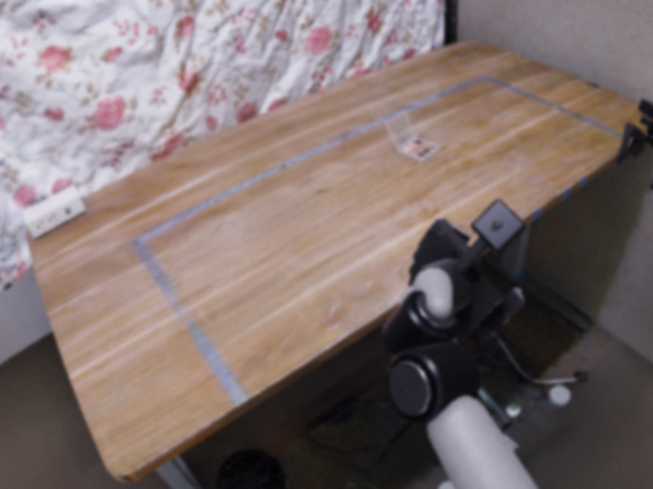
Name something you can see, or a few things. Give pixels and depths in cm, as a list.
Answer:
- white box (40, 216): 104.3 cm

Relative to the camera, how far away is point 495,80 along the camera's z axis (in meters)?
1.390

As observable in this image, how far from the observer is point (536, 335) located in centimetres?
175.5

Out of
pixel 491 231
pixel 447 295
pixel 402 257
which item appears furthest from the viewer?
pixel 402 257

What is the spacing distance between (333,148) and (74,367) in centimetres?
71.6

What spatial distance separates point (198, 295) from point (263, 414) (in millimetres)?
921

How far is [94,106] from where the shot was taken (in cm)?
103.0

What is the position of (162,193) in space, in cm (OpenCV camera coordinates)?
(-36.2, -11.4, 112.3)

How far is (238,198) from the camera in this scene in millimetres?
1068

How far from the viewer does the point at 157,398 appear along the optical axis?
0.716 metres

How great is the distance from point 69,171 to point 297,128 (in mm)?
557

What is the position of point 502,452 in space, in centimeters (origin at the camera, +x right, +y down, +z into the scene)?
(13.6, 16.2, 37.1)

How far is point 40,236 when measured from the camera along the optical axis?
3.491 ft

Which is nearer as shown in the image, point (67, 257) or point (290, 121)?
point (67, 257)

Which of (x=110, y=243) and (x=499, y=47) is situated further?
(x=499, y=47)

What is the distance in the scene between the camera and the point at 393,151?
1137mm

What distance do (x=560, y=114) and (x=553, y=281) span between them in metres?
0.853

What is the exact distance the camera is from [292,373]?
731mm
